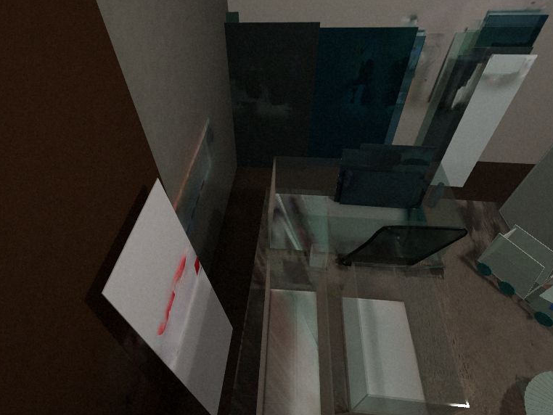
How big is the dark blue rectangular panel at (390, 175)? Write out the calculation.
Real size ~ 35.3 cm
Edges: (339, 172), (424, 178)
Apparent size = sqrt((424 - 339)**2 + (178 - 172)**2) = 85 px
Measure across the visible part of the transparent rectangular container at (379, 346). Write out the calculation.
Real size ~ 30.2 cm
Edges: (344, 346), (449, 338)
Apparent size = sqrt((449 - 344)**2 + (346 - 338)**2) = 105 px
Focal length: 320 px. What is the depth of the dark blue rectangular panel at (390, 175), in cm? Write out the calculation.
Depth = focal length * real size / apparent size = 320 * 35.3 / 85 = 132.9 cm
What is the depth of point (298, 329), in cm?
112.4
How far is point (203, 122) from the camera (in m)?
1.806
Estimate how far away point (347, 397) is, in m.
0.984
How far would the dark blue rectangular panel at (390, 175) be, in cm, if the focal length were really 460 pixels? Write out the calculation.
Depth = focal length * real size / apparent size = 460 * 35.3 / 85 = 191.0 cm
